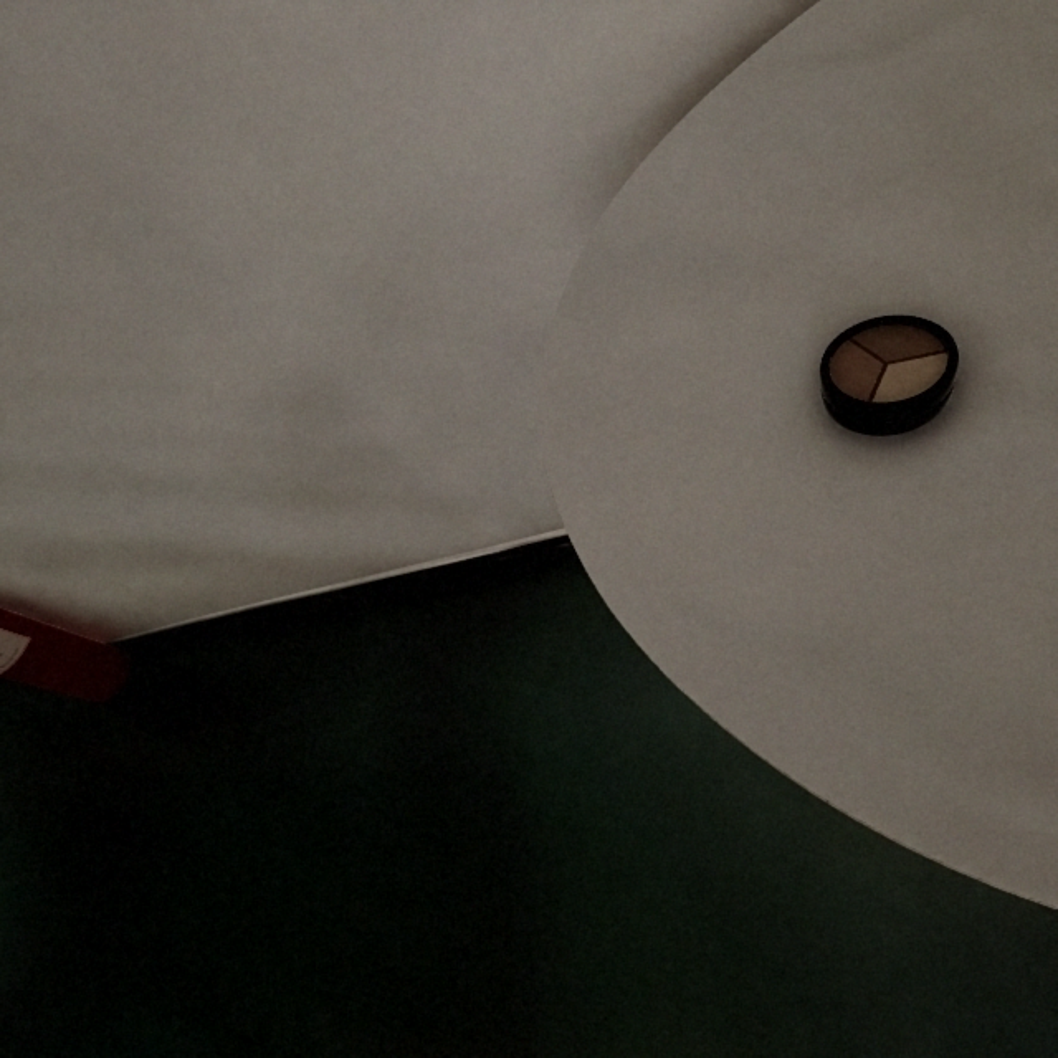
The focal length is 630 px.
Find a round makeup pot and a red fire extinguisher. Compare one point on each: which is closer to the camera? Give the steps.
Round makeup pot: pixel (875, 367), depth ≈ 25.9 cm
Red fire extinguisher: pixel (40, 660), depth ≈ 135.6 cm
Depths: 25.9 < 135.6
Closer: round makeup pot
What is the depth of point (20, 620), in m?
1.341
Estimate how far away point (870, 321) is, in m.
0.268
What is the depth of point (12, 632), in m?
1.312
